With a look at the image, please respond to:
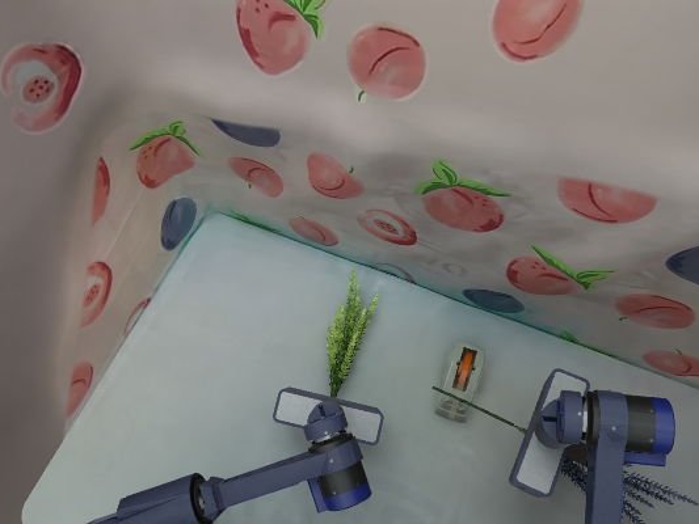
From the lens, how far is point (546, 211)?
73.8 centimetres

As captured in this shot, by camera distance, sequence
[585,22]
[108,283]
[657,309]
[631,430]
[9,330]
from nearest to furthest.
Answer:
[585,22], [631,430], [9,330], [657,309], [108,283]

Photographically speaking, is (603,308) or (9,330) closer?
(9,330)

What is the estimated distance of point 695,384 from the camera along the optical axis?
1007mm

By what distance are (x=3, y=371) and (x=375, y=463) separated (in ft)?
1.802

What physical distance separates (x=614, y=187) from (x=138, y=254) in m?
0.735

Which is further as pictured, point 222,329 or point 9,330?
point 222,329

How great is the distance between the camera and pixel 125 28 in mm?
719

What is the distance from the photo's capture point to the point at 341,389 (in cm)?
102.0

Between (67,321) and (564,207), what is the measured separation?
0.695 m

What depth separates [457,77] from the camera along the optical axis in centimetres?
62.9

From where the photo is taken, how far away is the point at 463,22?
1.873ft

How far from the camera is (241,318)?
3.556 ft

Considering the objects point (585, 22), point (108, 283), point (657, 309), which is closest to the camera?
point (585, 22)

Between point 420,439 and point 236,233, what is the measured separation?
51.2 cm

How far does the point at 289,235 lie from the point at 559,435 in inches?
26.39

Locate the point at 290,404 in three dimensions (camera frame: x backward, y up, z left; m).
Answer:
(-0.840, -0.197, 0.082)

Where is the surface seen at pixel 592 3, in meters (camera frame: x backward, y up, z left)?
(-0.506, 0.215, -0.201)

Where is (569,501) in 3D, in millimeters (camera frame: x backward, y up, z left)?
(-932, -366, -337)

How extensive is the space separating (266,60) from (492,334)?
61.1 cm

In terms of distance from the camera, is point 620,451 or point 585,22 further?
point 620,451

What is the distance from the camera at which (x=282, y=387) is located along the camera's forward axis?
3.355 feet

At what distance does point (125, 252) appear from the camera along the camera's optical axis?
97.4 centimetres
